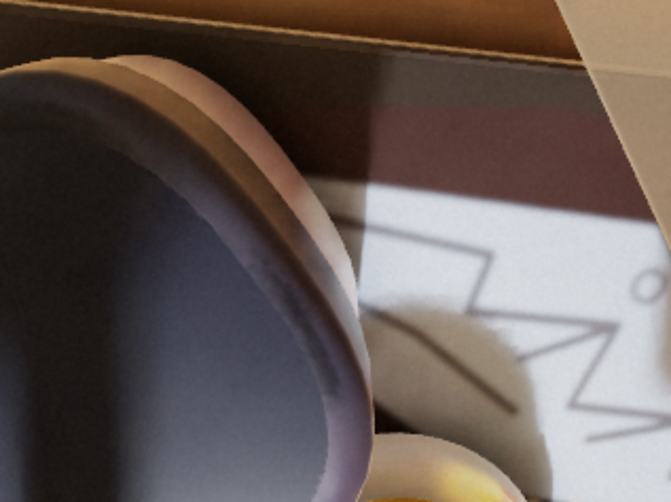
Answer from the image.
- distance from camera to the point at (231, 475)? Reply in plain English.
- The point at (231, 475) sits about 3.8 in away.
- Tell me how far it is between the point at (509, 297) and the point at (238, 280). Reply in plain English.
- approx 2.5 in
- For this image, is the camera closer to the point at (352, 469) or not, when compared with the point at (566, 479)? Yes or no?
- Yes
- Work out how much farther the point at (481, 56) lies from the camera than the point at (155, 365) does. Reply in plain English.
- 1.6 in.
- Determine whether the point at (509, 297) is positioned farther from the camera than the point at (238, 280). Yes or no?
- Yes
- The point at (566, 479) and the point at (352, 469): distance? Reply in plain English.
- They're about 2.6 in apart.
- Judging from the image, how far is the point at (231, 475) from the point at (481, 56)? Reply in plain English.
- Straight line: 2.8 in.
